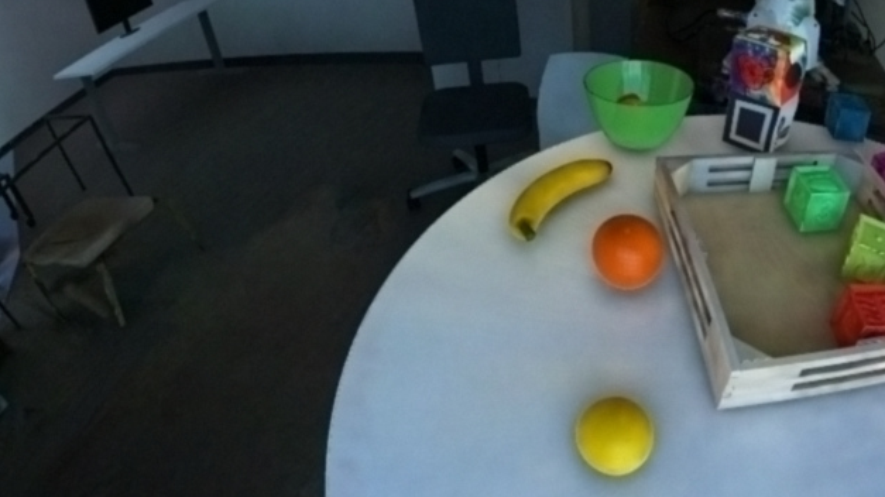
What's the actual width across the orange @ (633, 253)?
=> About 2.7 inches
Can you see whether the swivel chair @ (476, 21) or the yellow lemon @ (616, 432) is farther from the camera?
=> The swivel chair
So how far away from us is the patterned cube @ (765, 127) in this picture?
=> About 24.4 inches
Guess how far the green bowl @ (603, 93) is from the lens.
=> About 29.6 inches
